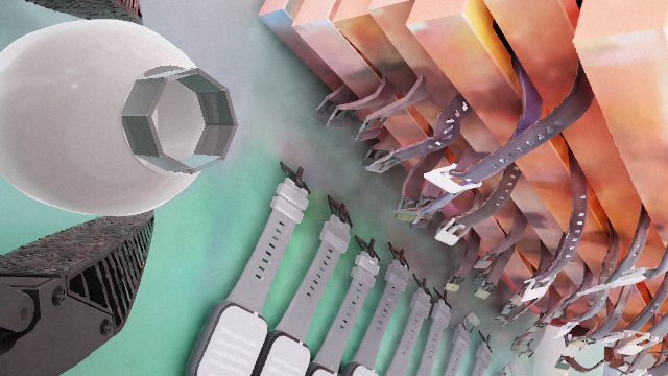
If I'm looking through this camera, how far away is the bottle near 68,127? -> 144 mm.
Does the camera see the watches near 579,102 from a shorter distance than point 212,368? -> Yes.
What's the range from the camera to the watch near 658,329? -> 226 mm.
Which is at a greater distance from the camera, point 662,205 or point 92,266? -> Point 662,205.
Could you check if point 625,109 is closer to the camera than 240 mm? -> Yes.
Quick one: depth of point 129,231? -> 163 mm.
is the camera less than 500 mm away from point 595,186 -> Yes.
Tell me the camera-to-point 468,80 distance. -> 225 mm.
